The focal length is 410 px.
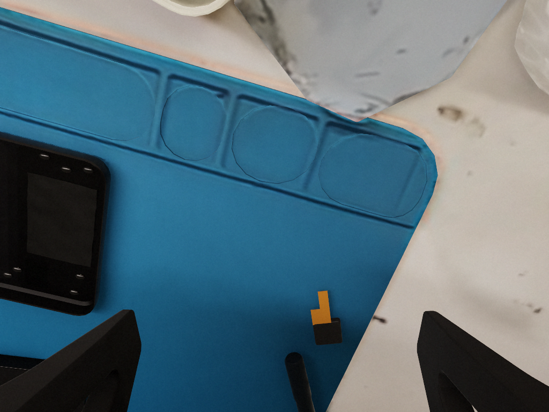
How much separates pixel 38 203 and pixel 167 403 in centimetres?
11.6

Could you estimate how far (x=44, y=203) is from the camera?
0.513 feet

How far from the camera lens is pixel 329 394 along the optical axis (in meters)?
0.197

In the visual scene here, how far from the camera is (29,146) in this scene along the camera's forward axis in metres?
0.141

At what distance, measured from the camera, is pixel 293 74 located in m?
0.134

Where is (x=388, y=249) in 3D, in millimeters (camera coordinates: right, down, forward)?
(46, 17, 162)

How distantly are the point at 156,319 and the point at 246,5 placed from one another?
5.25 inches

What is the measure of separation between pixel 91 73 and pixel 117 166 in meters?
0.033

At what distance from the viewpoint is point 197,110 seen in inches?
5.63

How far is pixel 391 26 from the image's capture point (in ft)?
0.420

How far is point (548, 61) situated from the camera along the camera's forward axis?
114 millimetres

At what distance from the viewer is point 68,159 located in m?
0.149

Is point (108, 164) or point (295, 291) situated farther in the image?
point (295, 291)

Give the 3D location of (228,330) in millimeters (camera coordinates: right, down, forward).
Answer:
(-21, 56, 183)

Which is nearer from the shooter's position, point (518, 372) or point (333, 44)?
point (518, 372)

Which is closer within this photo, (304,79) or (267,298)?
(304,79)

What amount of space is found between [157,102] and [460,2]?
10.2 cm
